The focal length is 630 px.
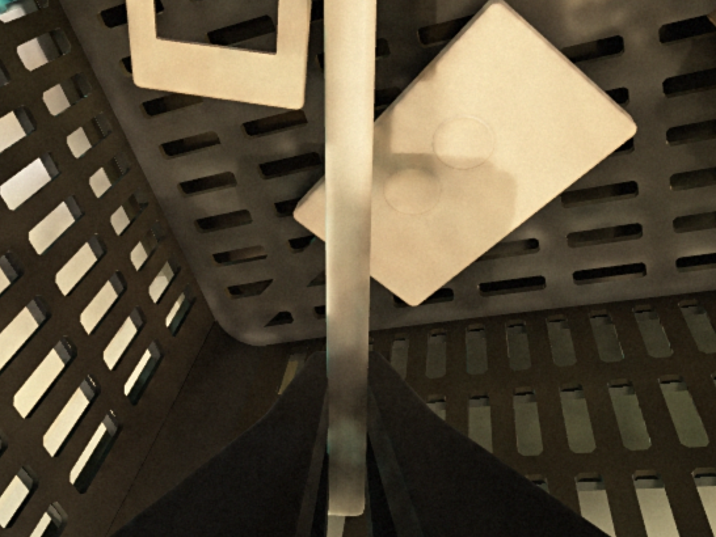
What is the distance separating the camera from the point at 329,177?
0.086 m

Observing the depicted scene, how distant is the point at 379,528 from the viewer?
4.05 inches

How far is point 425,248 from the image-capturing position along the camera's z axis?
26.6 centimetres

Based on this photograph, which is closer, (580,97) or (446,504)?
(446,504)

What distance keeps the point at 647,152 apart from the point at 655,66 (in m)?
0.035

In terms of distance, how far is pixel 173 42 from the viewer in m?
0.241

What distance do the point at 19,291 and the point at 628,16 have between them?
231mm

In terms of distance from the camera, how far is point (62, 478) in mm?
221

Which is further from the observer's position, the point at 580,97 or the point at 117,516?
the point at 117,516

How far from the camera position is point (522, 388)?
268 mm

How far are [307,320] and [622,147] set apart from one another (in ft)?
0.559

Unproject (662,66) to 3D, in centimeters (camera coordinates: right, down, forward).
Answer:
(11.1, -7.5, 22.7)

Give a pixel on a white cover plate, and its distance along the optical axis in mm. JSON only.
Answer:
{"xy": [352, 12], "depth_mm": 75}

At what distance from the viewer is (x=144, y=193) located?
0.284 metres

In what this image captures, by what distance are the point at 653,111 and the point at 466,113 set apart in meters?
0.073

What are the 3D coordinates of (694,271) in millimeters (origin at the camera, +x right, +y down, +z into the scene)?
(143, 0, 276)

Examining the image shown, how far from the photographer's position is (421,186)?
249mm
